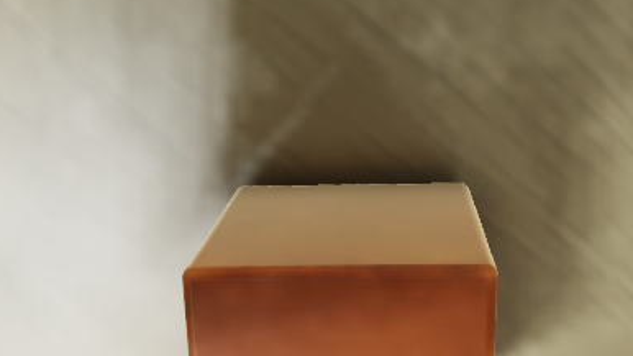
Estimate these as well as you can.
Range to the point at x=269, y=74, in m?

Roughly 0.130 m.

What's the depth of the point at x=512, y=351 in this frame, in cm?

Roughly 13.9 cm.

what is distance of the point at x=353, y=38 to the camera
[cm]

Roughly 12.7 cm.

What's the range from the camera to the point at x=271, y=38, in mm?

Roughly 129 mm.

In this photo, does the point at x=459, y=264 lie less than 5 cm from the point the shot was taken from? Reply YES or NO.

NO.

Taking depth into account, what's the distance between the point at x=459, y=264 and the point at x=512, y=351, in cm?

Roughly 5.2 cm.

